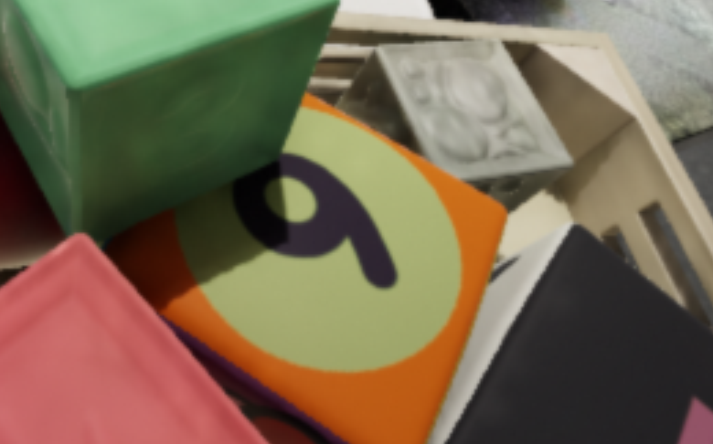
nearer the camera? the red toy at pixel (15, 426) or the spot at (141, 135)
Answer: the red toy at pixel (15, 426)
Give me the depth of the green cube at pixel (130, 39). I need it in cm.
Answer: approximately 10.1 centimetres
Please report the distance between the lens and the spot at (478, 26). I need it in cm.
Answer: approximately 25.6 centimetres
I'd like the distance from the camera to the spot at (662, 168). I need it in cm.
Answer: approximately 26.1 centimetres
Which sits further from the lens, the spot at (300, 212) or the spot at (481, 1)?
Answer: the spot at (481, 1)
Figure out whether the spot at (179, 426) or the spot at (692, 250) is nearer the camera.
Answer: the spot at (179, 426)
